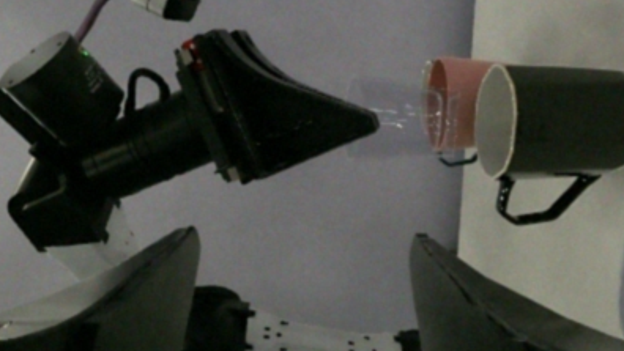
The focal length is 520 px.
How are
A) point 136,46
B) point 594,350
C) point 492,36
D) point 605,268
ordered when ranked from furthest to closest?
point 136,46, point 492,36, point 605,268, point 594,350

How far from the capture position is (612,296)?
0.425m

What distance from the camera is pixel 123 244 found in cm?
45.9

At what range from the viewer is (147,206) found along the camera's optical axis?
915 millimetres

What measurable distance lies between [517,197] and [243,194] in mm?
468

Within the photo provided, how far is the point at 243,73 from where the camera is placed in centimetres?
34.6

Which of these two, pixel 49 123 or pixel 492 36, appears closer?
pixel 49 123

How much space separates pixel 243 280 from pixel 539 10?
66.0cm

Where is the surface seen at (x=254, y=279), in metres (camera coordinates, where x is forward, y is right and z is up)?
(0.954, -0.108, -0.194)

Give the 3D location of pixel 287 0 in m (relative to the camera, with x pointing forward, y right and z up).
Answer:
(0.824, -0.039, 0.276)

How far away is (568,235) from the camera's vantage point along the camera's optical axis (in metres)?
0.499

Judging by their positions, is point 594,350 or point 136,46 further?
point 136,46

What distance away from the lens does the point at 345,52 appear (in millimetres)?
846

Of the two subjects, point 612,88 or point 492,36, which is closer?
point 612,88

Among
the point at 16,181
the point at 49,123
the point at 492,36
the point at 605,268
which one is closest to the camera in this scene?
the point at 49,123

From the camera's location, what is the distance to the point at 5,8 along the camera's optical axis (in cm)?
82.4

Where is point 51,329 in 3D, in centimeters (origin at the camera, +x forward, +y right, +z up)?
(7.3, -3.7, -2.2)

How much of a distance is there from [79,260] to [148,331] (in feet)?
1.207

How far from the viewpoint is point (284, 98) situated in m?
0.344

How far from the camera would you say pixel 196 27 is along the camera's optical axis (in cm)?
83.4

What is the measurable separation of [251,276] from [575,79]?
71.6 centimetres

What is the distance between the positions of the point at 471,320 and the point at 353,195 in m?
0.815

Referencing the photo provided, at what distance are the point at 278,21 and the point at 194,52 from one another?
531 millimetres
